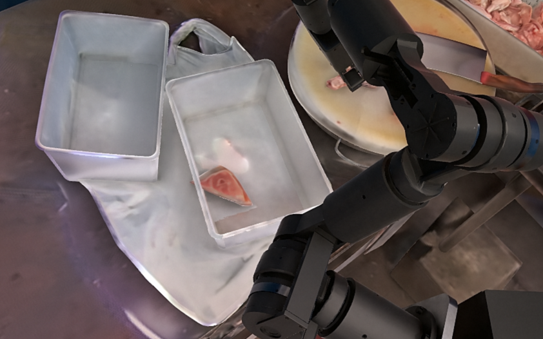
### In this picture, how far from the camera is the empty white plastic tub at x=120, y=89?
I'd say 115.7 cm.

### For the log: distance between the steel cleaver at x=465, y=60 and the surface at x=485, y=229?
The distance is about 87.7 cm.

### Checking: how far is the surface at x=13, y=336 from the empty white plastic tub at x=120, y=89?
Roughly 50.5 cm in a straight line.

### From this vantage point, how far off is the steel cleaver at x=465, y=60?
I'd estimate 117.8 cm.

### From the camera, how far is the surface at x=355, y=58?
Somewhere near 62.7 cm.

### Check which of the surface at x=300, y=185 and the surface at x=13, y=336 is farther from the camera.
The surface at x=300, y=185 is further.

